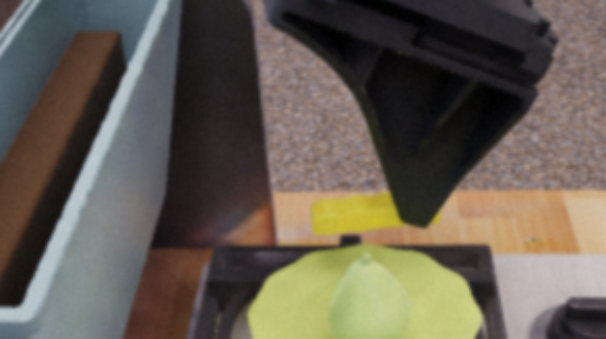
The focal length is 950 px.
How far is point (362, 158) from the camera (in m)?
1.597
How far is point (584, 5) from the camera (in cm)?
207.1
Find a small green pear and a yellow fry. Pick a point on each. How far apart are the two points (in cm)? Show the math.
Small green pear: pixel (367, 323), depth ≈ 36.0 cm
Yellow fry: pixel (327, 213), depth ≈ 38.7 cm
Difference in the image plane ≈ 4.5 cm
Depth difference = 38.7 - 36.0 = 2.7 cm
Total distance = sqrt(difference in the image plane^2 + depth difference^2) = sqrt(4.5^2 + 2.7^2) = 5.2 cm
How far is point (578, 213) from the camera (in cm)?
51.6
